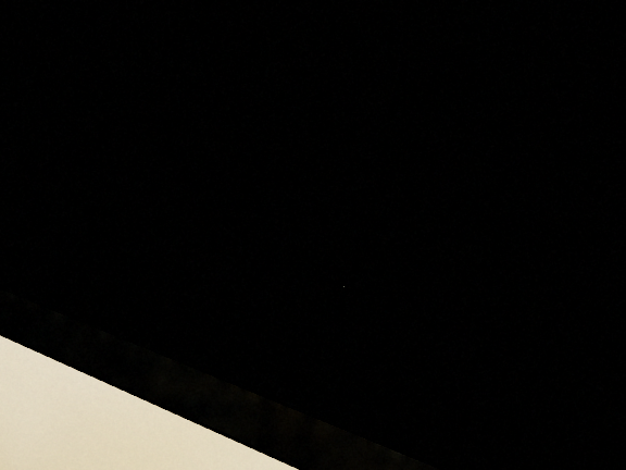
The point at 239,440 lies at roughly 4.98 metres from the camera.
The depth of the point at 187,23 is 3.33 metres.
Of the two, the point at 375,289 and the point at 606,273, the farther is the point at 375,289.
The Euclidean distance from the point at 187,23 to the point at 606,273 measures 1.29 metres.
